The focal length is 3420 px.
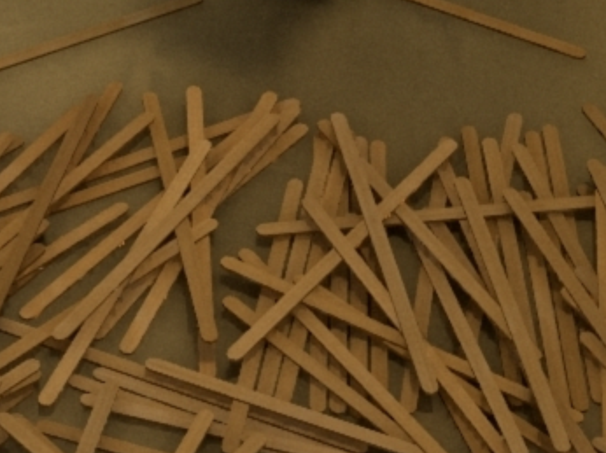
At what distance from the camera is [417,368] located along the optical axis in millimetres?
1149

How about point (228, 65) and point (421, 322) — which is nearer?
point (421, 322)

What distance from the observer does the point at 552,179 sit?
1232mm

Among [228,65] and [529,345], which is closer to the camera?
[529,345]

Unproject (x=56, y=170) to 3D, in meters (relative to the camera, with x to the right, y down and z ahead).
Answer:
(-0.087, -0.020, 1.211)

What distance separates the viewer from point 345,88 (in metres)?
1.263

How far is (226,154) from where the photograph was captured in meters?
1.219

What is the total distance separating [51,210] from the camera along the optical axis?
1.201m

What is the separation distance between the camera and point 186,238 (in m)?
1.188

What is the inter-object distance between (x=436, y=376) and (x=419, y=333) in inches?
0.72

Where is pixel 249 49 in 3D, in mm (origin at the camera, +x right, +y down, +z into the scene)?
(-20, -66, 1274)

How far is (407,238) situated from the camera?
1.208 meters

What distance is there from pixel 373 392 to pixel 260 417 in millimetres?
39

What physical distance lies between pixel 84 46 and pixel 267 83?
0.070 m

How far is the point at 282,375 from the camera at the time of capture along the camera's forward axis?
45.41 inches

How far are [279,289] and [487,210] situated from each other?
0.087 m

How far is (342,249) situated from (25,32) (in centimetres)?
16.7

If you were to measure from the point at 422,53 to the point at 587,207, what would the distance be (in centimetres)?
10.2

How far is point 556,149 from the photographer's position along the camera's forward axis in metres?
1.243

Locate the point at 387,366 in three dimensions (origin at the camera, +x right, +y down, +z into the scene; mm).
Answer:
(29, 48, 1164)

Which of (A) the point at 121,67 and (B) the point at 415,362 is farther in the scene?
(A) the point at 121,67
